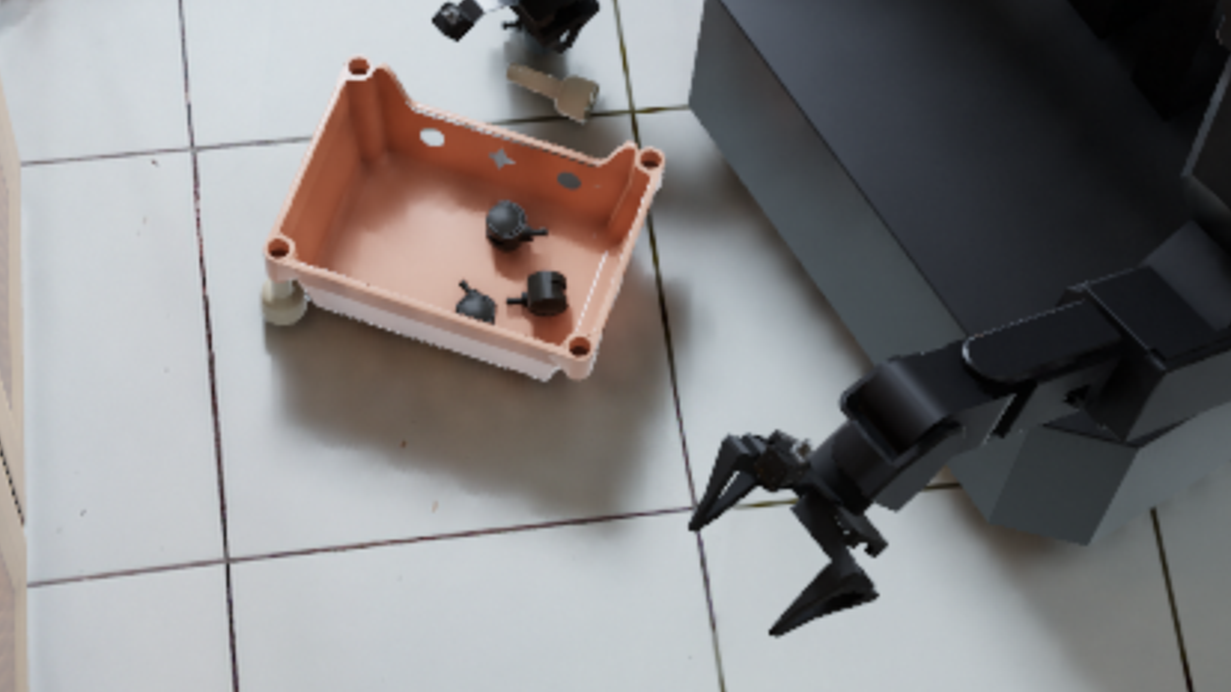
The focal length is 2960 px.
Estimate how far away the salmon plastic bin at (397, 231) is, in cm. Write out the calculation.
True size ≈ 30.4 cm
Opposite edges: (301, 167), (625, 273)
Size in the image = √((625 - 301)² + (273 - 167)²) = 341 px
Depth = focal length × true size / size in the image = 2960 × 30.4 / 341 = 263.9 cm
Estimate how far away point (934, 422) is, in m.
2.068
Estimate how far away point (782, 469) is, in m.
2.024
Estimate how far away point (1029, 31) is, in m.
2.546
